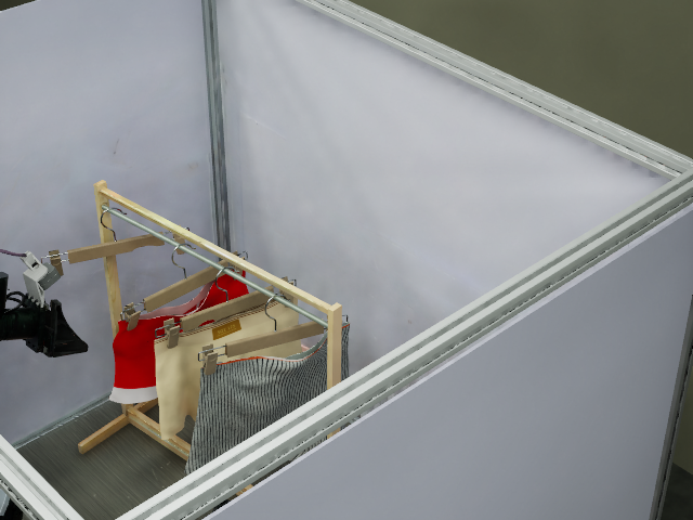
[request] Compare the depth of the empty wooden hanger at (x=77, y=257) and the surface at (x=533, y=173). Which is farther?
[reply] The empty wooden hanger at (x=77, y=257).
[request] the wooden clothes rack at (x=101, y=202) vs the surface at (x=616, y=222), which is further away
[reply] The wooden clothes rack at (x=101, y=202).
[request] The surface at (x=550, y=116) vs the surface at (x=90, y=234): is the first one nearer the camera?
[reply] Yes.
